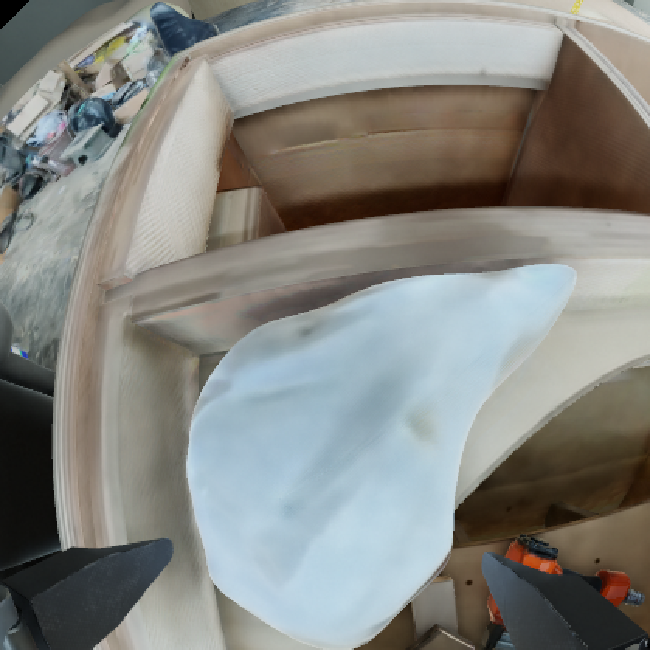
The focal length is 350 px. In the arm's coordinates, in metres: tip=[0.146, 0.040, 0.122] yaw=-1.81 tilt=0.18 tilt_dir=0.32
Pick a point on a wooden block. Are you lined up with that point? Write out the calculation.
Wooden block: at (441, 649)
Spot straight below the gripper: (342, 526)
Error right in the picture ~ 0.075 m
Error up in the picture ~ -0.238 m
Picture right, in the arm's axes = (cos(yaw), sin(yaw)) = (cos(-1.81), sin(-1.81)) = (-0.237, -0.972)
Picture up, in the arm's axes = (-sin(yaw), cos(yaw)) = (0.972, -0.237)
Move = error right * picture right + error up * picture up = 0.075 * (-0.237, -0.972) + (-0.238) * (0.972, -0.237) = (-0.249, -0.016) m
Target = tip + move = (0.146, 0.040) + (-0.249, -0.016) = (-0.103, 0.024) m
Distance to move = sqrt((-0.249)**2 + (-0.016)**2) = 0.250 m
Lined up (within 0.02 m)? 0.250 >= 0.02, so no
